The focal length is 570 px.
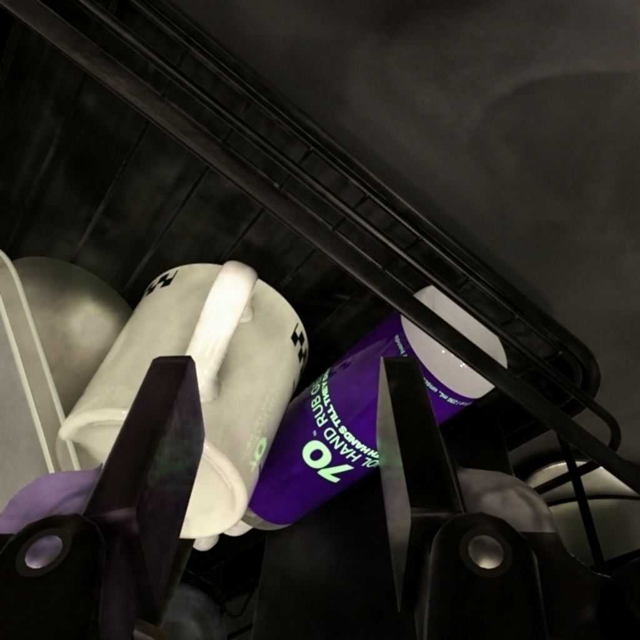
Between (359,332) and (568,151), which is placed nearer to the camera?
(568,151)

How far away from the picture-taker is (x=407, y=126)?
246mm

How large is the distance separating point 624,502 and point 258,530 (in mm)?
254

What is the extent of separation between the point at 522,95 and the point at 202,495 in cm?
20.1

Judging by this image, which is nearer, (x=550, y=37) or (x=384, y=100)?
(x=550, y=37)

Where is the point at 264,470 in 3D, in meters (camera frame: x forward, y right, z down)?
(0.261, -0.025, 0.069)

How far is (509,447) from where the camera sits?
292 mm

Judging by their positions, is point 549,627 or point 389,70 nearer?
point 549,627

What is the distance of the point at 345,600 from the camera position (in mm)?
237

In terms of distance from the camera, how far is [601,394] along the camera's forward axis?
31.5 centimetres

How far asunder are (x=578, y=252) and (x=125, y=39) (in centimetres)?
21.0

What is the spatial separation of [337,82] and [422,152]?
0.05 metres

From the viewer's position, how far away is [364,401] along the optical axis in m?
0.22

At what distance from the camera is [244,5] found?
0.23 m

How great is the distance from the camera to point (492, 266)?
280 millimetres

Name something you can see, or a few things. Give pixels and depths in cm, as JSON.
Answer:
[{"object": "black dish rack", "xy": [277, 197], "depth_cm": 14.3}]

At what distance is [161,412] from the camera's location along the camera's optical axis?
8.8 cm

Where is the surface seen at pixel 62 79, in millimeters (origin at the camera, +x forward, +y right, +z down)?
(241, -109, -102)
